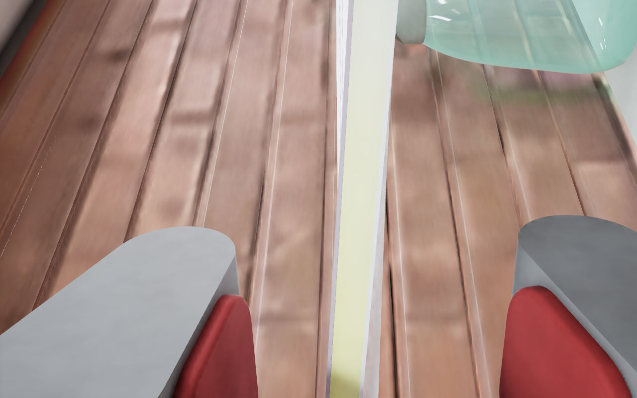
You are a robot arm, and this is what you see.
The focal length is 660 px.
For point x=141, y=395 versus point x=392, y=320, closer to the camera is point x=141, y=395.
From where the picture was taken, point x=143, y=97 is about 0.74m away.
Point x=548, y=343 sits 0.09m from the camera.
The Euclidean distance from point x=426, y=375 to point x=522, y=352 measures 0.42m.
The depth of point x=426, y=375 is 0.49m.
